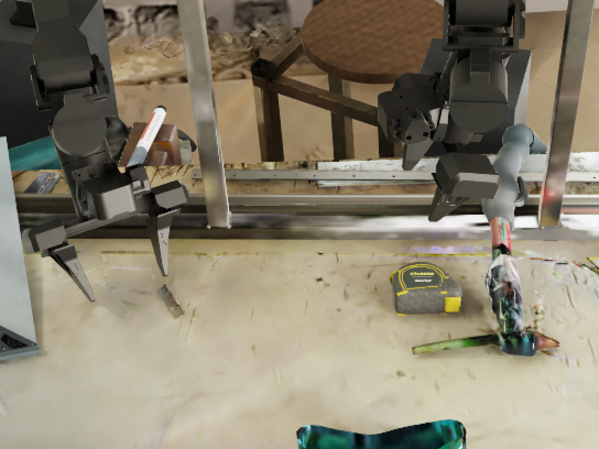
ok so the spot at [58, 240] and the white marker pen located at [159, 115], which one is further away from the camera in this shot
white marker pen located at [159, 115]
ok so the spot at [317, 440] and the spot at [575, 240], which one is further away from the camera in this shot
spot at [575, 240]
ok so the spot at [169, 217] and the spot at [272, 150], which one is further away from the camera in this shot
spot at [272, 150]
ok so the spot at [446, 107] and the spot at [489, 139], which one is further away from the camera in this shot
spot at [489, 139]
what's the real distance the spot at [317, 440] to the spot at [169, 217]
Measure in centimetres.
34
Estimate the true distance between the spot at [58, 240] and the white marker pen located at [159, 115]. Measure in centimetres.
45
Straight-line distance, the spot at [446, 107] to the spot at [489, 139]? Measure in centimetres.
50
